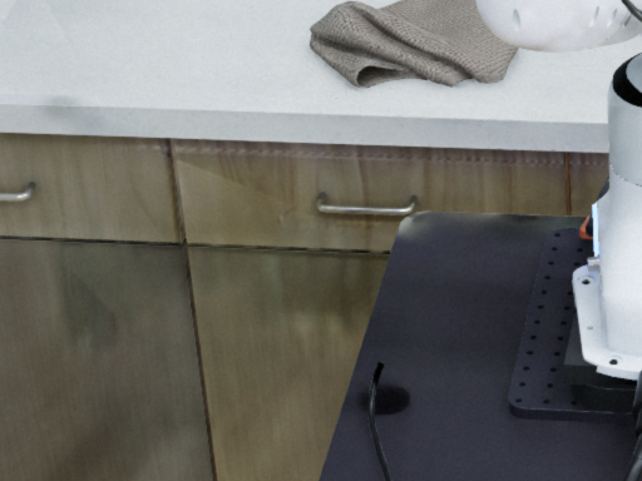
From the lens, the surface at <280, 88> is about 10.6 ft away.
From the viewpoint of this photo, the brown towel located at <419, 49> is 10.6 ft away.
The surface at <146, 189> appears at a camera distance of 10.9 ft.
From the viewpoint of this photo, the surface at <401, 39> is 10.6 ft away.
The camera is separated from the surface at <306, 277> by 11.0 ft.
